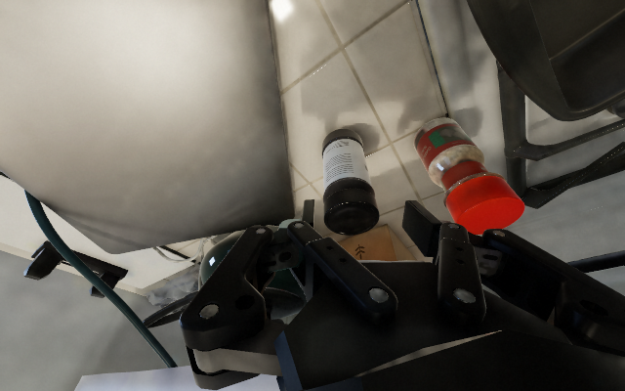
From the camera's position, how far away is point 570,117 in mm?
157

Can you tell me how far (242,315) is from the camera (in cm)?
6.6

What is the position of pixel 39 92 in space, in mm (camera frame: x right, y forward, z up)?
(-195, 163, 74)

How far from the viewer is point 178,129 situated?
0.203m

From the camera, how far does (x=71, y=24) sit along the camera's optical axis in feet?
0.471

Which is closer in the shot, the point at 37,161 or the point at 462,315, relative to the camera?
the point at 462,315

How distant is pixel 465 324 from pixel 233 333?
65 millimetres

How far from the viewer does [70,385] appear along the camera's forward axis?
44.0cm

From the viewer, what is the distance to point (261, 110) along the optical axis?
8.17 inches

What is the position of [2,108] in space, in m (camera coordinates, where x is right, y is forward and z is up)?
(-0.225, 0.165, 0.063)

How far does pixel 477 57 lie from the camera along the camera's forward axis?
202mm

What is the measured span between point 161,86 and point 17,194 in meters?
0.324

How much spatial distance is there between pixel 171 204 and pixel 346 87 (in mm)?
227

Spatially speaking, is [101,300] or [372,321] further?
[101,300]

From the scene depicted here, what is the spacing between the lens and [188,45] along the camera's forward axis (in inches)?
6.43

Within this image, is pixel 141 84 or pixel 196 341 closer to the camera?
pixel 196 341

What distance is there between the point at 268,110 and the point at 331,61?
70 millimetres
